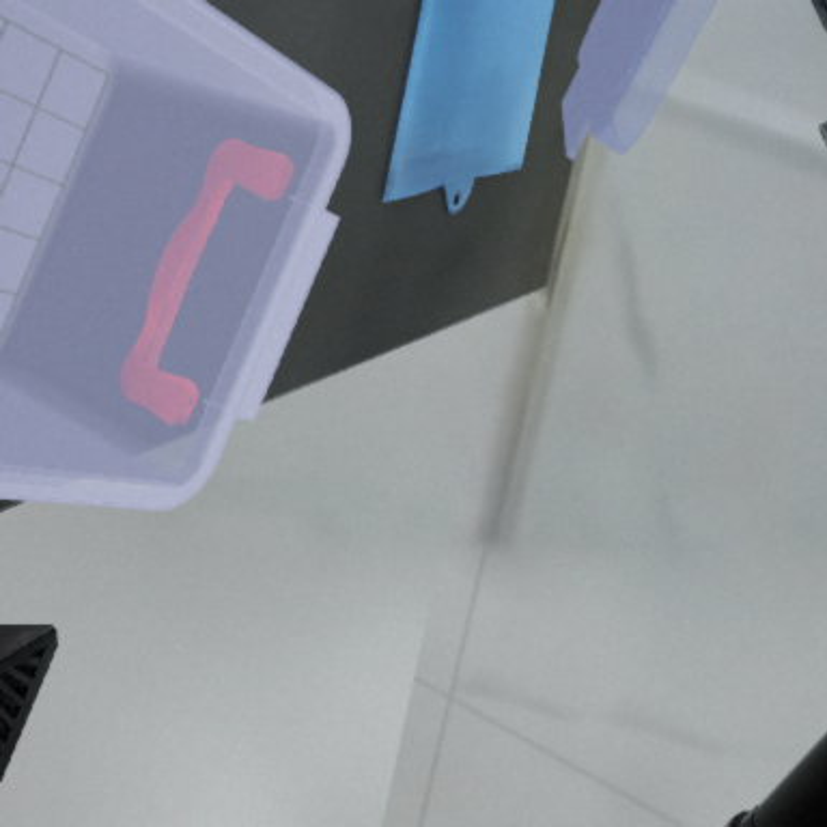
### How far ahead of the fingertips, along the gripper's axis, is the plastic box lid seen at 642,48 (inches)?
5.4

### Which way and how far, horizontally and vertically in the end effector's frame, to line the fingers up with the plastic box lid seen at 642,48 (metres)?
right: 0.094, then up: 0.056

